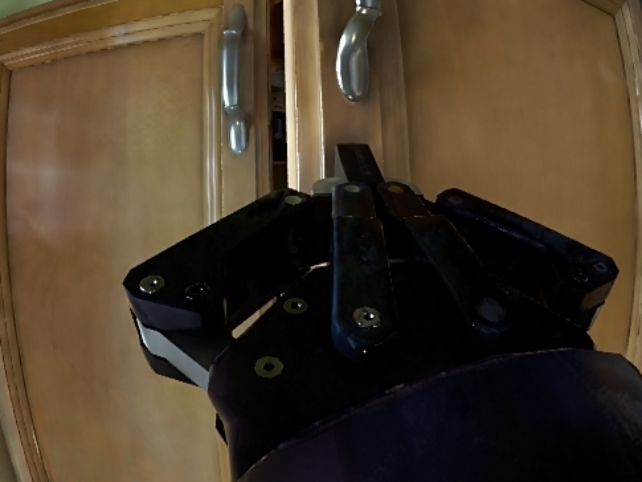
Along the viewing direction, how far away is the surface at (270, 195) (inches)? Digits only.
4.8

Along the viewing direction, how far away is the surface at (50, 163) (inches)? Digits only.
14.2

Along the viewing direction, how far away is the surface at (579, 171) (inches)? Digits only.
10.1

Along the viewing direction, how far away is the surface at (324, 170) (inches)? Digits only.
6.8

Along the viewing direction, how far away is the surface at (430, 329) (inches)? Digits only.
3.3

Along the viewing direction, how far away is the surface at (636, 225) (inches)? Digits only.
11.5

What's the distance to the surface at (397, 223) from the camera position (inches)? Digits only.
4.4

